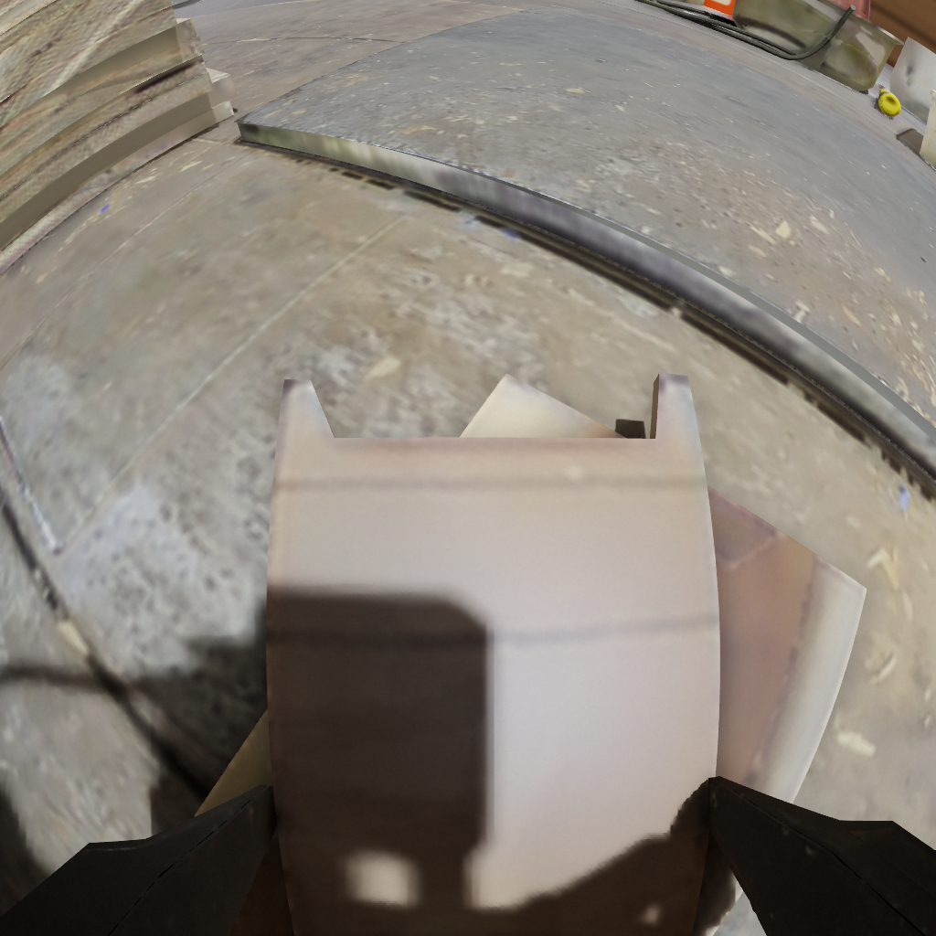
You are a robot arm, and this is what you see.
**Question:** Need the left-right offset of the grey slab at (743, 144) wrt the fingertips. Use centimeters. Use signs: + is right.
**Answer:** 12.9

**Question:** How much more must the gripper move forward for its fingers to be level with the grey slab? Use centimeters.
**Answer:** 8.3

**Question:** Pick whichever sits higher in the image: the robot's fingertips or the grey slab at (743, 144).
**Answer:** the grey slab at (743, 144)

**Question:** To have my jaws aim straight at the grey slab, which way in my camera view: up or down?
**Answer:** up

